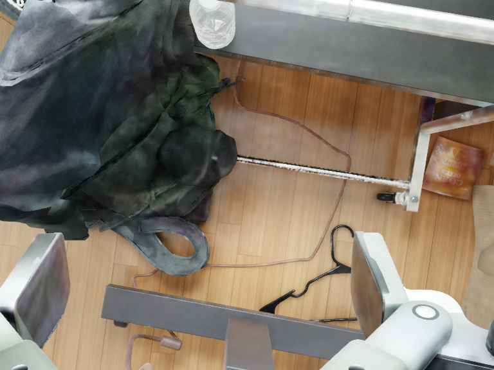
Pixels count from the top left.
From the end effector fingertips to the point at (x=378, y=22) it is 37.6 cm.
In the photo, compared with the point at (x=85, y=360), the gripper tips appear higher.
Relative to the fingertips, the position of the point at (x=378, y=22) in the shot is higher.
